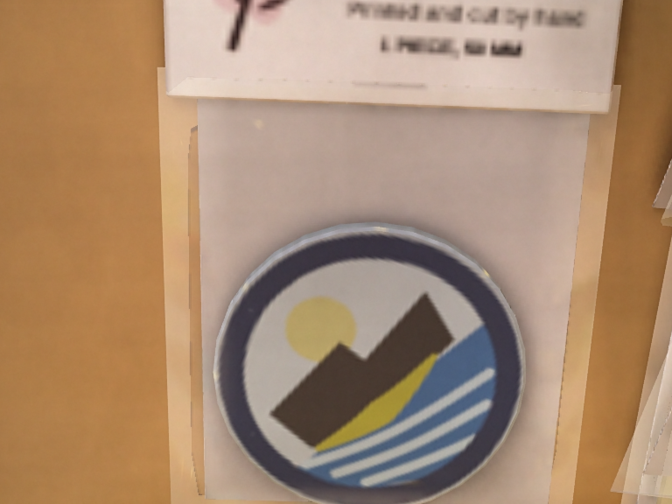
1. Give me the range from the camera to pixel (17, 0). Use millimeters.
129 millimeters.
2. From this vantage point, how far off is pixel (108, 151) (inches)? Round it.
5 inches.
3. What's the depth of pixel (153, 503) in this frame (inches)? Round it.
6 inches.
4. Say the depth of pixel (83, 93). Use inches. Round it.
5 inches.
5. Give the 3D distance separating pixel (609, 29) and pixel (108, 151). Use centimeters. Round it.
7 centimeters.
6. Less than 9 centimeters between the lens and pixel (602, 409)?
No.
